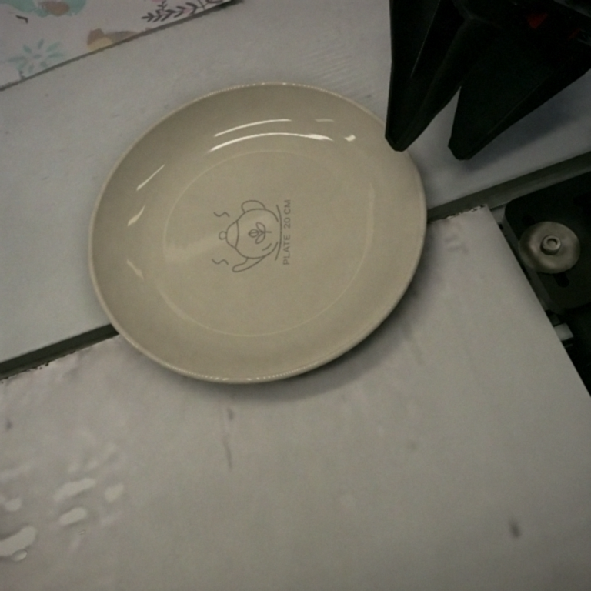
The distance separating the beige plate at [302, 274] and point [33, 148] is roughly 22.2 centimetres.
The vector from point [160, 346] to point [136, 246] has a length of 7.5 centimetres.
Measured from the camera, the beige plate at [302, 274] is 35.6 centimetres away.
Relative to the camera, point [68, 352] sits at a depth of 37.7 centimetres.
